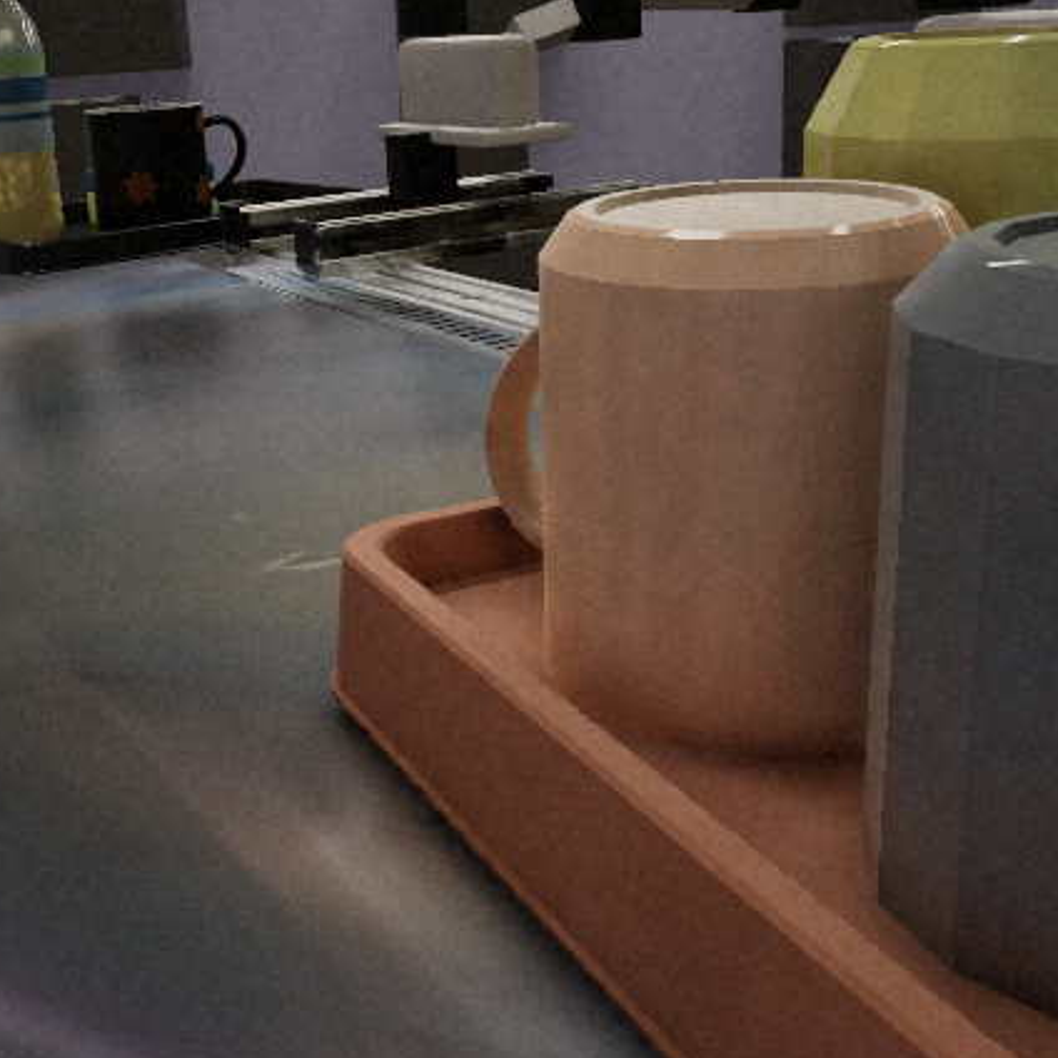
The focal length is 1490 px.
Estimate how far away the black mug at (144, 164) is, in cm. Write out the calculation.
Actual size ~ 11.7 cm
Endpoints: (89, 171), (246, 152)
Size in pixels = sqrt((246 - 89)**2 + (171 - 152)**2) = 158 px
Depth = focal length * actual size / size in pixels = 1490 * 11.7 / 158 = 110.3 cm
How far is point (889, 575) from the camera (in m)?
0.202
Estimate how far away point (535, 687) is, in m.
0.249
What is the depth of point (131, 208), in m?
1.051
